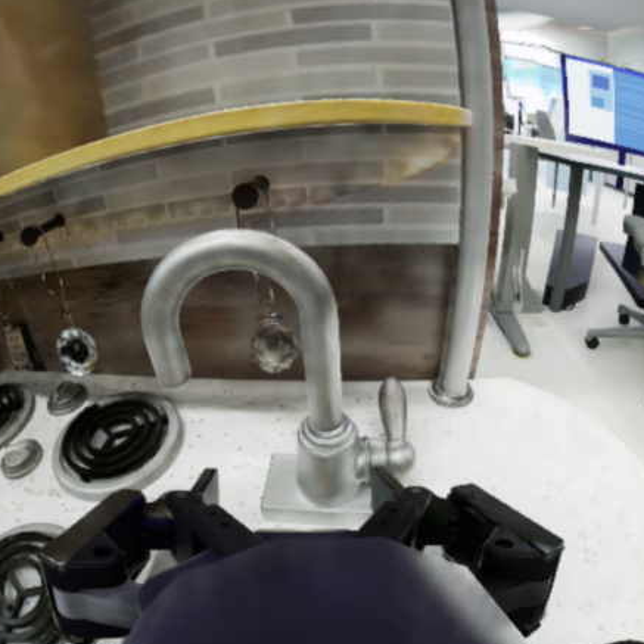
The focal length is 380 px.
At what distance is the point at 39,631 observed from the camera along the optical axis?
12.5cm

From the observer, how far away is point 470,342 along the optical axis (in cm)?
30.4

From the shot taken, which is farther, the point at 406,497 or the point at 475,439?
the point at 475,439

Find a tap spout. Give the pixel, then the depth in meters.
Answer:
[165,311], 0.165 meters

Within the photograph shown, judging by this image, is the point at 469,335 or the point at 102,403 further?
the point at 102,403

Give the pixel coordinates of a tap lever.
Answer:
(392,416)

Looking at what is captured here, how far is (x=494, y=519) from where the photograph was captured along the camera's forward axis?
0.098 meters

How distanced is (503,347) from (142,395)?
4.513ft

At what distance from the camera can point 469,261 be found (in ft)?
0.880

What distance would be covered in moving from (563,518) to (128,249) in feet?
1.332

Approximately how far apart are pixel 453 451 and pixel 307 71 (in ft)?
0.991

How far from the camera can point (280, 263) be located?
0.161 metres

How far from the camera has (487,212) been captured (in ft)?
0.818

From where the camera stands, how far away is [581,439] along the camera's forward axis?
27.3 cm

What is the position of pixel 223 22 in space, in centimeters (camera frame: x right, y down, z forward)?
(-6.1, -20.7, 19.6)

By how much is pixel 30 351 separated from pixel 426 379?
485 mm

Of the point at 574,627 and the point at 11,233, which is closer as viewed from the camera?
the point at 574,627

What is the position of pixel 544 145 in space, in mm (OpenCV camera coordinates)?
(757, -590, 1022)

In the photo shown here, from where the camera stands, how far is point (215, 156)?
24.6 centimetres
